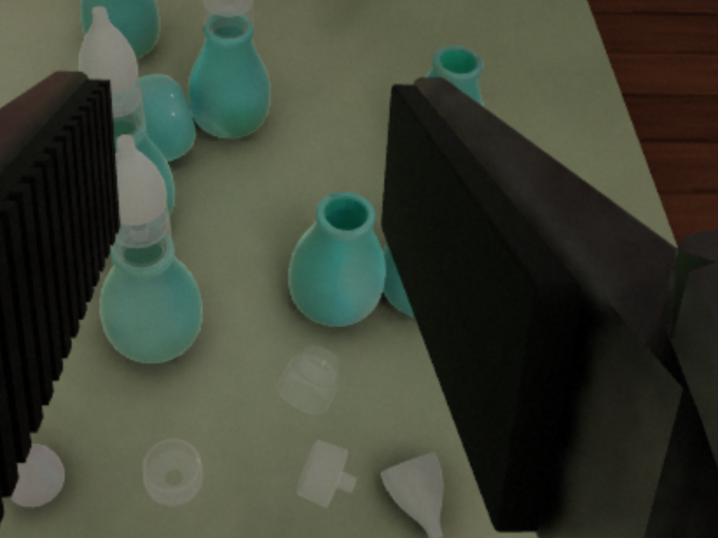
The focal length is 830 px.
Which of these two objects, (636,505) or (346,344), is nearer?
(636,505)

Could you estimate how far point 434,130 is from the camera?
8.9 centimetres

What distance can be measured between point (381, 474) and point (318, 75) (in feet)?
0.689

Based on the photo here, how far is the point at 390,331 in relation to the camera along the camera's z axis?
0.326m

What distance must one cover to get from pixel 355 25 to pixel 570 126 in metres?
0.121

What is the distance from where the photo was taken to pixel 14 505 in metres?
0.267

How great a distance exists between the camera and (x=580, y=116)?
0.412 metres

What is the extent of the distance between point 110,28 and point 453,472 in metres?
0.190

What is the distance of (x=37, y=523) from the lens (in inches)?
10.42

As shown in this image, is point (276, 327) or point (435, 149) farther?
point (276, 327)

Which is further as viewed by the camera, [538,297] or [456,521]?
[456,521]

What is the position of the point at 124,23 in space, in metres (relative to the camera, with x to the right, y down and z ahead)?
(-0.107, -0.112, 0.377)

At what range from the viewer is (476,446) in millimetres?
67

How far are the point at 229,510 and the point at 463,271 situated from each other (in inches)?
8.87

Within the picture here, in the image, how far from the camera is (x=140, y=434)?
0.287 metres

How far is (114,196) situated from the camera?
0.109 meters

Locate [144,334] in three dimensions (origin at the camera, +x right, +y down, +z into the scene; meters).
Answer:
(-0.074, 0.023, 0.282)
